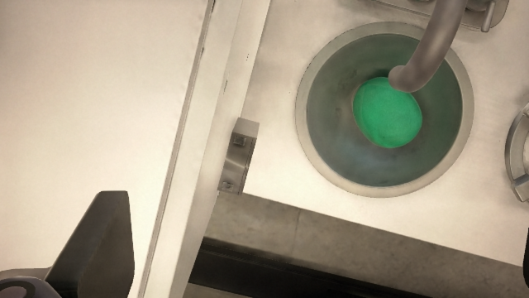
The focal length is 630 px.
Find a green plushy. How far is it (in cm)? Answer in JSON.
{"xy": [390, 128], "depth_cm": 59.5}
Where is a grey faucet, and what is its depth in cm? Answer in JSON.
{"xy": [434, 40], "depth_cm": 41.3}
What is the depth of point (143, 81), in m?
0.207
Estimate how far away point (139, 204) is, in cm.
21.6
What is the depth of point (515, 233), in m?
0.611
